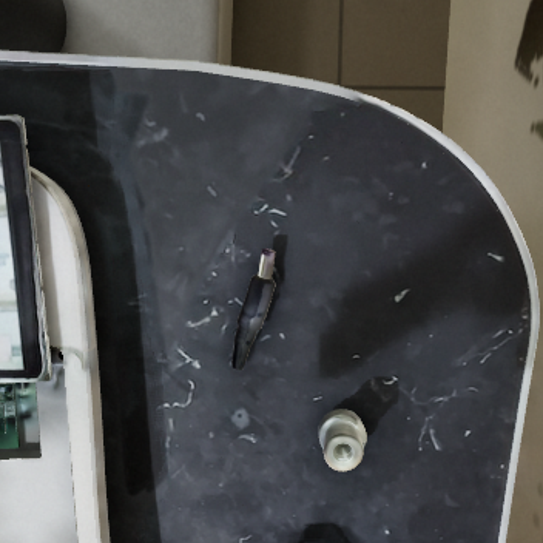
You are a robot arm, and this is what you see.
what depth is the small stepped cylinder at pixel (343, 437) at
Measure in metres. 0.21 m
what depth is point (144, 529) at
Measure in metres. 0.24 m
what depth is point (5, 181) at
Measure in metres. 0.20 m
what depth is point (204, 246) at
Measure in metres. 0.23 m
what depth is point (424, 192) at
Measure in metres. 0.23 m
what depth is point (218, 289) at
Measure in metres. 0.23 m
